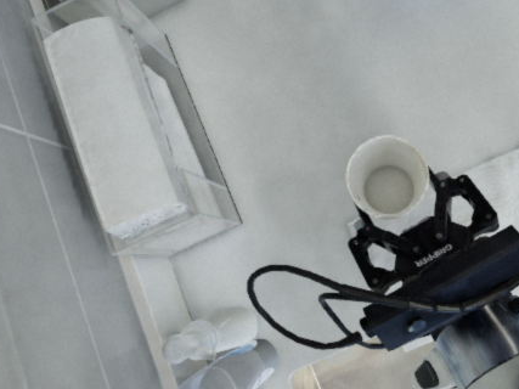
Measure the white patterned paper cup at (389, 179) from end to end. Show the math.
Actual span ≈ 8.5 cm
Endpoints: (357, 147), (416, 206)
Apparent span = √((416 - 357)² + (206 - 147)²) = 83 px
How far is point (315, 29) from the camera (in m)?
0.74
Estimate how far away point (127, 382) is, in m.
0.52
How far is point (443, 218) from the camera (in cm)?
50.5
